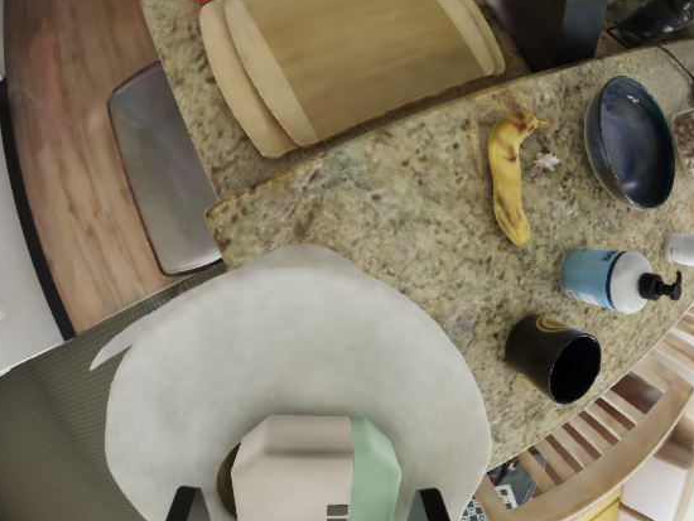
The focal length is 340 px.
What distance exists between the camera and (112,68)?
1.177m

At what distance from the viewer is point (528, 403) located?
0.412 metres

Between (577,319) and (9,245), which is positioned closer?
(577,319)

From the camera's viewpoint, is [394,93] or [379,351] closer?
[379,351]

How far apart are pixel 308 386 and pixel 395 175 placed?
0.312m

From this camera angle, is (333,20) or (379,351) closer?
(379,351)

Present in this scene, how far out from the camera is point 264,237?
36.2 cm

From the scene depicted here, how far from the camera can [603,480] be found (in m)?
0.385

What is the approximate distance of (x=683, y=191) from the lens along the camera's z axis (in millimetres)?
418

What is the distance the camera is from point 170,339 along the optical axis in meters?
0.089

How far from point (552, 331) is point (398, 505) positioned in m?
0.319

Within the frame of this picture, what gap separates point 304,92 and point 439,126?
190 mm

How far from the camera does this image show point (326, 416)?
0.300ft

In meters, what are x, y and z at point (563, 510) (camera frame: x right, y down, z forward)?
(0.357, 0.392, 0.372)

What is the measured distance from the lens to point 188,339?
8.9cm

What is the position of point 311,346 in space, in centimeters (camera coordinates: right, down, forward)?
(-1.0, 2.3, 9.1)

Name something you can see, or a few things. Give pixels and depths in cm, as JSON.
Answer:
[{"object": "wooden chair", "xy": [569, 501], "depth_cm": 38.3}, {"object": "wooden cutting boards", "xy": [331, 48], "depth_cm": 42.6}, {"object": "clear jar", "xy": [678, 128], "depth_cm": 38.5}, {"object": "dark blue bowl", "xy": [612, 116], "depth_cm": 38.0}]

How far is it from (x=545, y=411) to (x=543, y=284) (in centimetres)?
19.5
